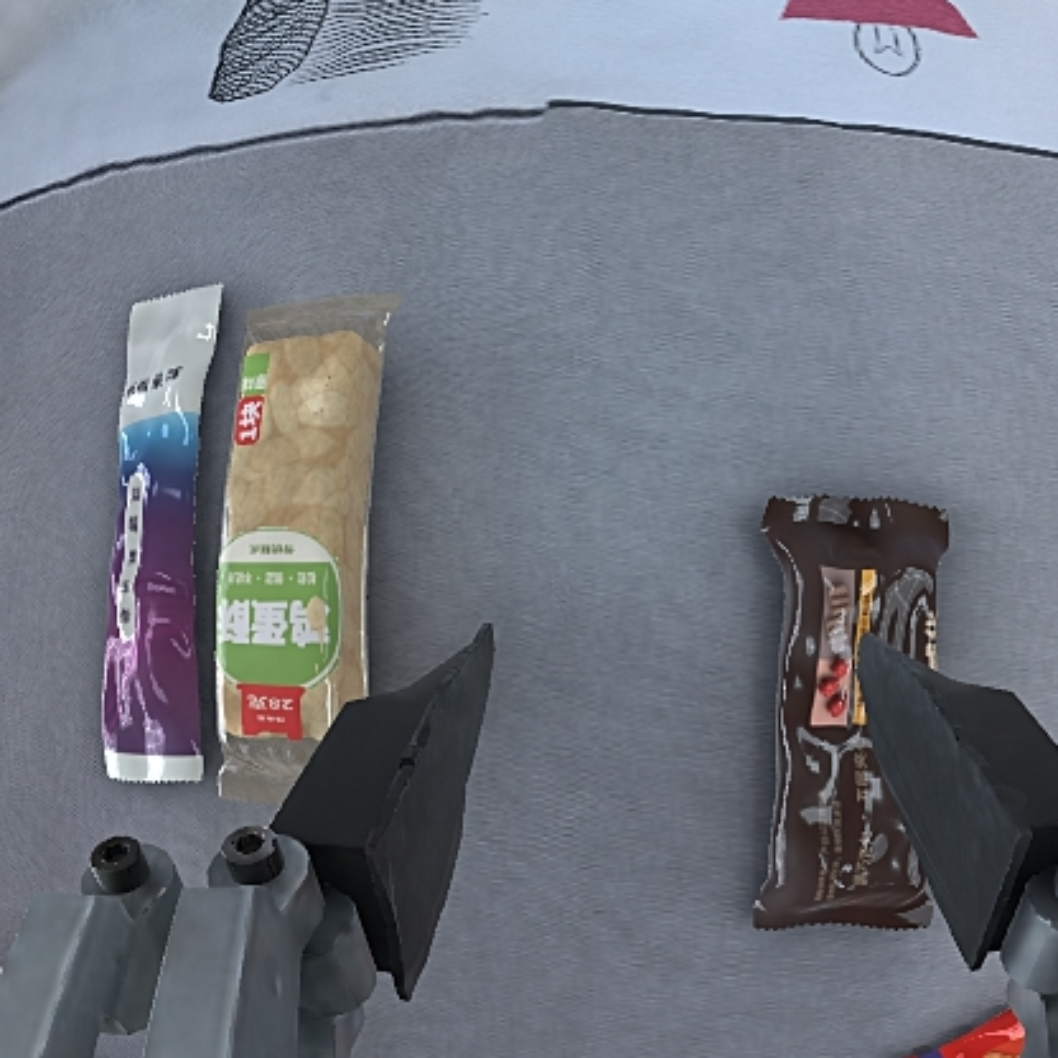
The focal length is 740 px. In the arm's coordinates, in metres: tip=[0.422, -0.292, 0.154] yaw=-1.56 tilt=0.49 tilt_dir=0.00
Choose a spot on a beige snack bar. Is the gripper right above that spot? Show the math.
Beige snack bar: at (268, 715)
Going straight down, the gripper lands at: (659, 653)
Offset right in the image: about -0.098 m
Offset up in the image: about -0.019 m
Image right, in the arm's axes = (cos(yaw), sin(yaw)) = (cos(-1.56), sin(-1.56)) = (0.011, -1.000)
Image up, in the arm's axes = (-sin(yaw), cos(yaw)) = (1.000, 0.011)
Move = offset right * image right + offset up * image up = -0.098 * (0.011, -1.000) + (-0.019) * (1.000, 0.011) = (-0.020, 0.098) m
New position = tip + move = (0.422, -0.292) + (-0.020, 0.098) = (0.402, -0.194) m
Distance to move = sqrt((-0.020)^2 + 0.098^2) = 0.100 m
Lined up (within 0.02 m)? 0.100 >= 0.02, so no
